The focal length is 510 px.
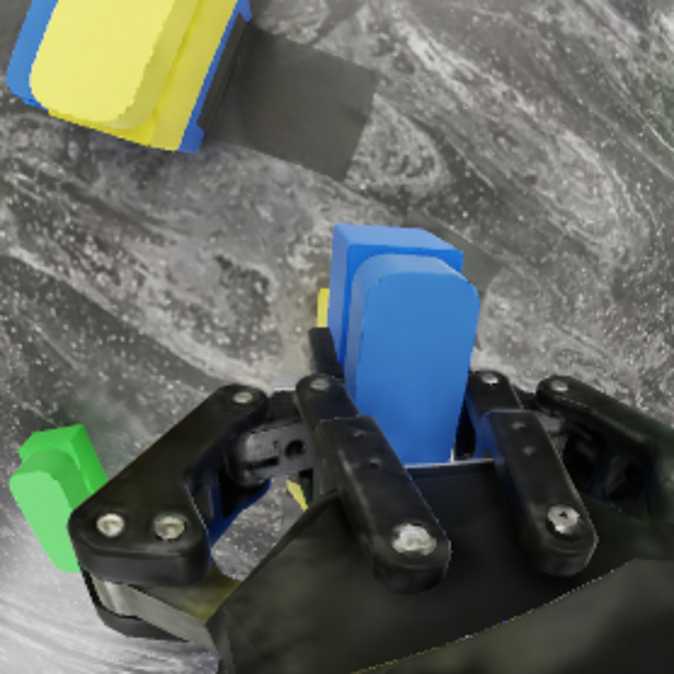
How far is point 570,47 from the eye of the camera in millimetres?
190

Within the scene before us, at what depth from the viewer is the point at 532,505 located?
0.254ft

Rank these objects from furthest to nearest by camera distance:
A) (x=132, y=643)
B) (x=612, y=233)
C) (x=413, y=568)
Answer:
1. (x=132, y=643)
2. (x=612, y=233)
3. (x=413, y=568)

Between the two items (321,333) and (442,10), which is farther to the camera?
(442,10)

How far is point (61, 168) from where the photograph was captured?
0.18 m

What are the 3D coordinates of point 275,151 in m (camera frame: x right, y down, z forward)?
(-0.024, -0.074, 0.194)

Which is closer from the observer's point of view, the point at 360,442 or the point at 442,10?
the point at 360,442

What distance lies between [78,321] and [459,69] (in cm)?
19.8

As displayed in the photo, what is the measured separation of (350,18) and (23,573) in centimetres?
35.0

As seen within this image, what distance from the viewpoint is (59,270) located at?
19.9 cm

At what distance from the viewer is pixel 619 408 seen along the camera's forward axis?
4.45 inches

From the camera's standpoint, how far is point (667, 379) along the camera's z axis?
0.823 ft

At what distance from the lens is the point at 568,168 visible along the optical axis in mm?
208

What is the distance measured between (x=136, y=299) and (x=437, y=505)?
16.5 cm

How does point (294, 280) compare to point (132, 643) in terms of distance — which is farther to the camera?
point (132, 643)

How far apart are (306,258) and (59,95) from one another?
0.417 ft

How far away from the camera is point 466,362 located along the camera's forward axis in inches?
4.80

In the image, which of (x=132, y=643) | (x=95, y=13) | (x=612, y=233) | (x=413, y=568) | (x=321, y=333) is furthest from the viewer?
(x=132, y=643)

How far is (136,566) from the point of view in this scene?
70 mm

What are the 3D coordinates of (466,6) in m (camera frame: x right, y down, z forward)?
(0.058, -0.138, 0.181)

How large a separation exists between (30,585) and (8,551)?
2.9 cm

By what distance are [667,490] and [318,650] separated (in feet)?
0.24

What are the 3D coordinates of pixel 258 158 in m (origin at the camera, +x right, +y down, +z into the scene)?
(-0.031, -0.071, 0.194)
